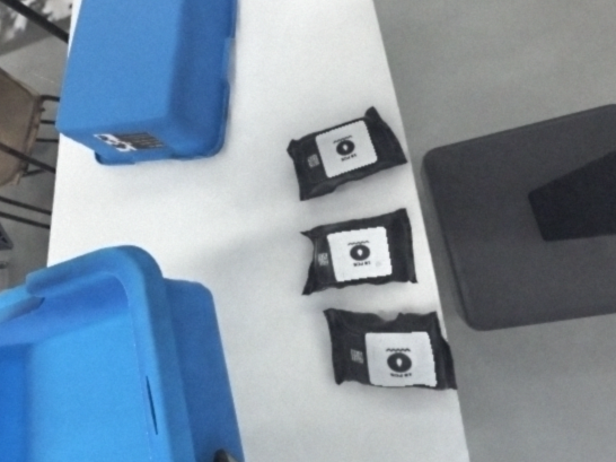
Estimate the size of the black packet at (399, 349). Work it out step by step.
True size ≈ 12.4 cm
Endpoints: (331, 348), (451, 351)
Size in pixels = √((451 − 331)² + (351 − 348)²) = 120 px
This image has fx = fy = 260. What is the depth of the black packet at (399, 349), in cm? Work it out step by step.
Depth = focal length × true size ÷ size in pixels = 260 × 12.4 ÷ 120 = 26.9 cm
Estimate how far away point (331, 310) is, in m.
0.287
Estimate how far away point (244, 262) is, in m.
0.353
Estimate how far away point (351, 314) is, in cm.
28.8
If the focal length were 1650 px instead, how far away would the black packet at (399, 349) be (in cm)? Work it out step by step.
Depth = focal length × true size ÷ size in pixels = 1650 × 12.4 ÷ 120 = 170.5 cm
